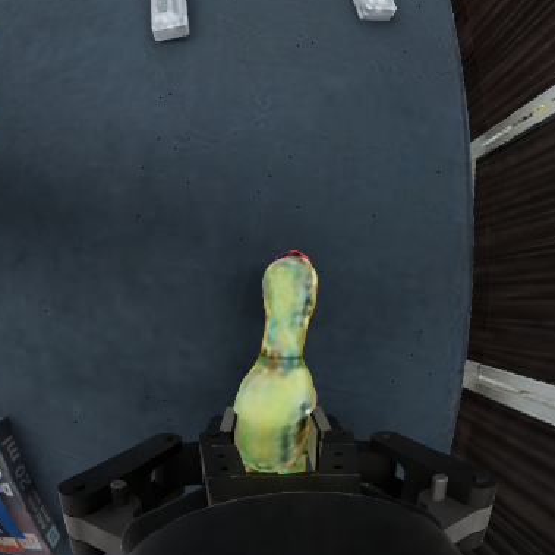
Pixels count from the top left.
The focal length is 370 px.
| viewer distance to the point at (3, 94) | 24 centimetres |
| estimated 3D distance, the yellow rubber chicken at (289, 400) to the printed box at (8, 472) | 23 centimetres |
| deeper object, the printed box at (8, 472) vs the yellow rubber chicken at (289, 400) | the printed box |
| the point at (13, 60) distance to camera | 24 centimetres |
